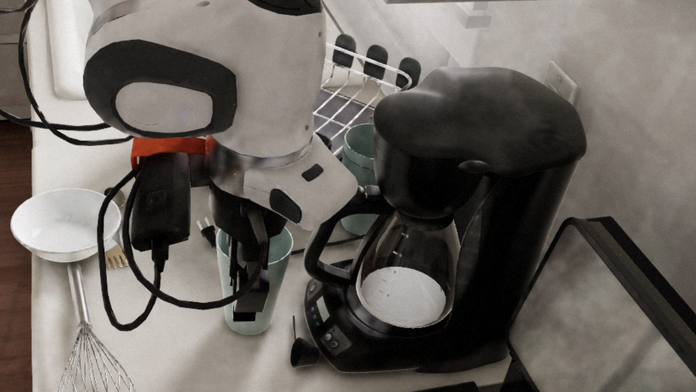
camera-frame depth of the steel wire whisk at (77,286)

~40.4 inches

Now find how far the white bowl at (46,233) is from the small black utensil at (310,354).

~15.9 inches

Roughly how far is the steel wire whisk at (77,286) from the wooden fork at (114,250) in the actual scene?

~3.8 inches

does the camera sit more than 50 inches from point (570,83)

no

